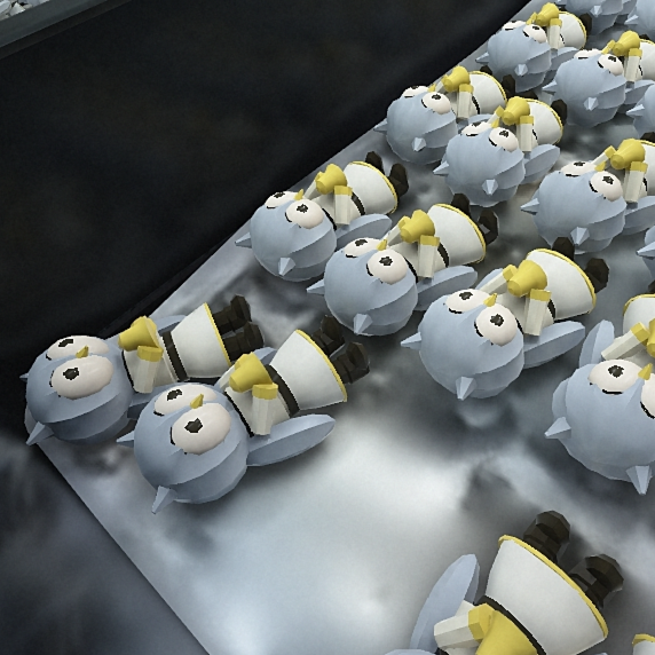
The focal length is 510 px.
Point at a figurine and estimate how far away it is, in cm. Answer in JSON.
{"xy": [569, 204], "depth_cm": 15.1}
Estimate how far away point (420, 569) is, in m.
0.115
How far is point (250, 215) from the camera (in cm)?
19.1
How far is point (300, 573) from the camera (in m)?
0.116
